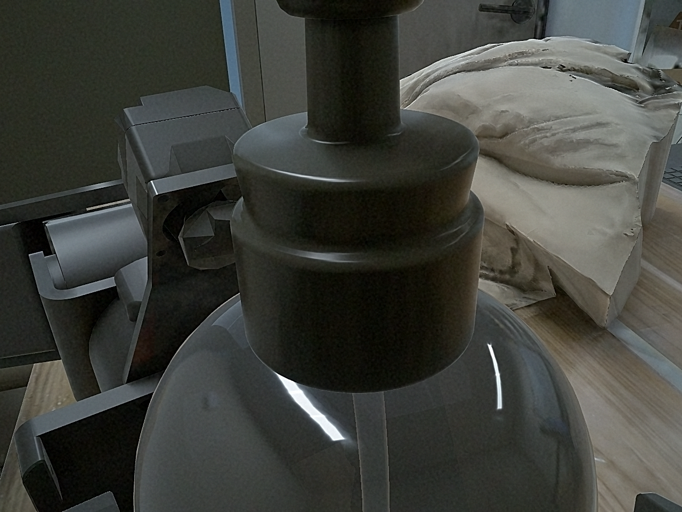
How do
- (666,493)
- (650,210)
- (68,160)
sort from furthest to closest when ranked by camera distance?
(68,160) → (650,210) → (666,493)

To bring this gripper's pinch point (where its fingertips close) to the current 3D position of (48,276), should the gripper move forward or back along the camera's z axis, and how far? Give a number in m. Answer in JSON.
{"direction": "forward", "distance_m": 0.094}

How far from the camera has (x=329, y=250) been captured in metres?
0.06

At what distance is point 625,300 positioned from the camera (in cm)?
50.1

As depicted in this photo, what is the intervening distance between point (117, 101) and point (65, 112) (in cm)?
15.2

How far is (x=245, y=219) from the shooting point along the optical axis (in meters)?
0.06

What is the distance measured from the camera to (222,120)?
0.12m

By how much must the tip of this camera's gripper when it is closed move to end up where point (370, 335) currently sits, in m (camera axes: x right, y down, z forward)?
(0.000, -0.040, -0.043)

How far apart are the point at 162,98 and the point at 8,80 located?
1.84m

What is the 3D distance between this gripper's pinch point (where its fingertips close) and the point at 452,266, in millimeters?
64

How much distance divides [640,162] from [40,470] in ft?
1.45

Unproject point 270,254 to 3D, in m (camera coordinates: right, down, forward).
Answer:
(-0.007, 0.000, 0.057)

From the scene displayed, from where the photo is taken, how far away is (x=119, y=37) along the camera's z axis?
5.503 ft

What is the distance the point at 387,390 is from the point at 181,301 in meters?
0.10

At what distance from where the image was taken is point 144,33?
5.549 feet

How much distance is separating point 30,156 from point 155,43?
0.52 meters

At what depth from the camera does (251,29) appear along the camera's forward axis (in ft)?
5.67

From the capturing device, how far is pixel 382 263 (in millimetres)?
54

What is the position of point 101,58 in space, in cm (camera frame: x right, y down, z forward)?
(-70.2, -57.8, 168.9)

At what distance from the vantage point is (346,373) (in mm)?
60

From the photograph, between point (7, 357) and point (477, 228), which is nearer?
point (477, 228)

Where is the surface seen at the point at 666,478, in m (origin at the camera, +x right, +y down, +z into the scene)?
(0.196, 0.134, 0.348)

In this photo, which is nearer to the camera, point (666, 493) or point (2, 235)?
point (2, 235)

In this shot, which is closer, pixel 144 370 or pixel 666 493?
pixel 144 370

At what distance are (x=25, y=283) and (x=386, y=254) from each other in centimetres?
25.5

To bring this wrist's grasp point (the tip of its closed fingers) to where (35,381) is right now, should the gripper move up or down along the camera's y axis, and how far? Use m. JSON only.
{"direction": "down", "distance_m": 0.047}

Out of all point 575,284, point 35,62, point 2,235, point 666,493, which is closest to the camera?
point 2,235
